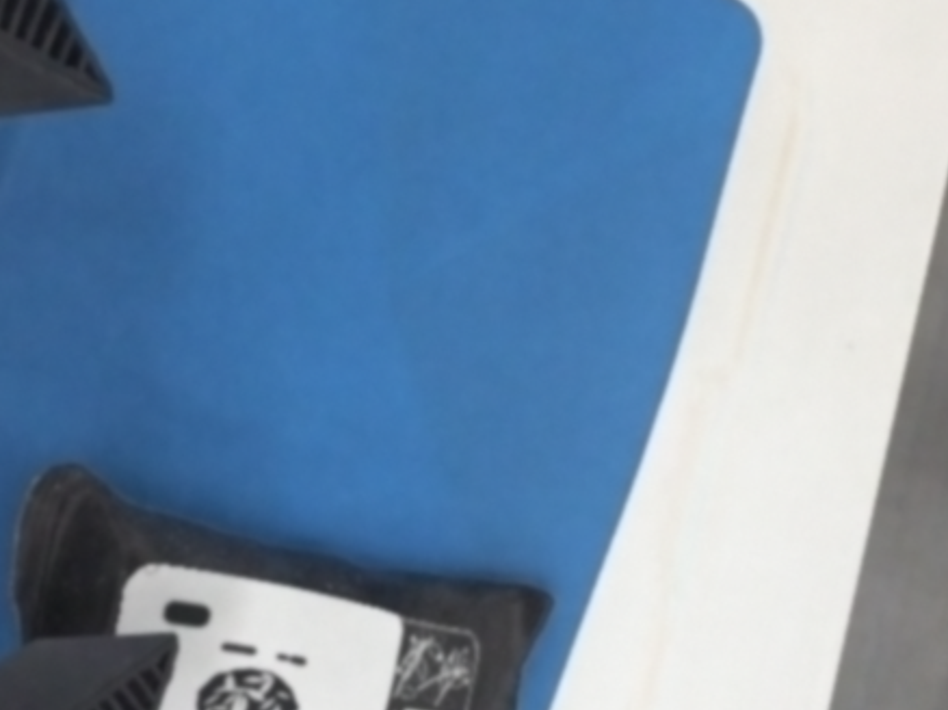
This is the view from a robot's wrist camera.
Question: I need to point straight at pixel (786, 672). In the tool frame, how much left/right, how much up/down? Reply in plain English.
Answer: Move the gripper 16.5 centimeters right and 13.5 centimeters down.

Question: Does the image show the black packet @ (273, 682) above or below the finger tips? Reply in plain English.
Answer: The black packet @ (273, 682) appears below the finger tips in the image.

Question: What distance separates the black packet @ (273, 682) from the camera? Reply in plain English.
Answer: 23.2 centimeters, roughly.

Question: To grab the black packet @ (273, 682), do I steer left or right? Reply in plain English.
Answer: Hmm, right.

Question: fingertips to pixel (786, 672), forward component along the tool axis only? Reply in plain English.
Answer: 26.2 centimeters forward.

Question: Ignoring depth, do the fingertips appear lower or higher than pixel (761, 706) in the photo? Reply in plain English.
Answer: The fingertips are higher in the photo.

